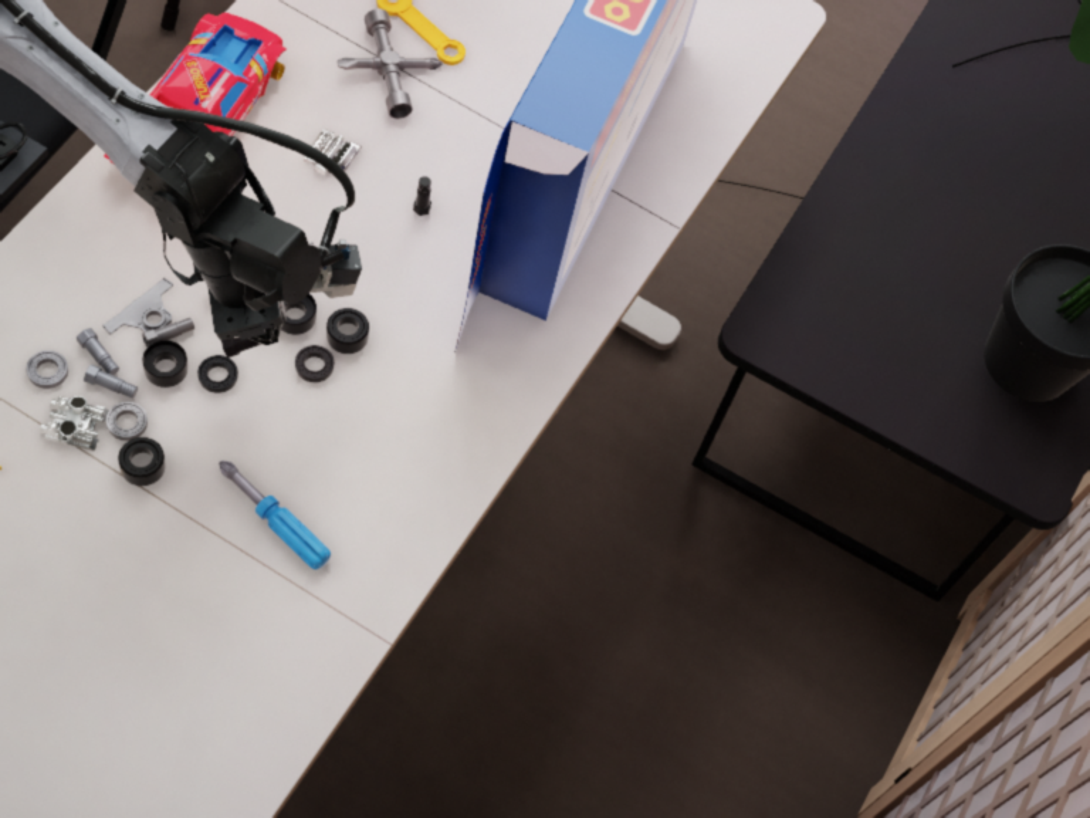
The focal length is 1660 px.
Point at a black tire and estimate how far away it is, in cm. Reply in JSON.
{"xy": [347, 344], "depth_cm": 174.2}
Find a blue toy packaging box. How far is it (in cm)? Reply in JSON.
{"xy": [537, 203], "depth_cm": 164.2}
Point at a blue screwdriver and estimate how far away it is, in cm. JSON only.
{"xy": [290, 536], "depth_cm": 163.1}
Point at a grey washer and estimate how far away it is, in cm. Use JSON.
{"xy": [112, 428], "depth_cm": 167.7}
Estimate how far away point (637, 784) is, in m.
2.346
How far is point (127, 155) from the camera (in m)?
1.400
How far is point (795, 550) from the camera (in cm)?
255.2
